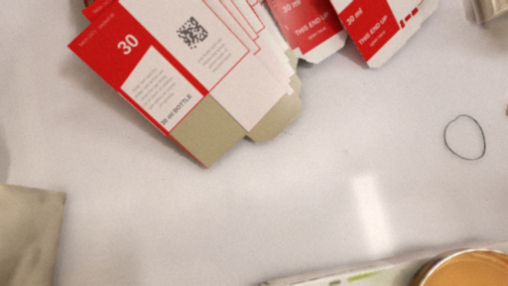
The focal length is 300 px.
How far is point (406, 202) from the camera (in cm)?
29.9
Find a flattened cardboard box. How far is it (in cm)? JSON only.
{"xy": [200, 67], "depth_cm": 27.4}
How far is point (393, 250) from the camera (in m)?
0.29
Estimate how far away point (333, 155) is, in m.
0.30
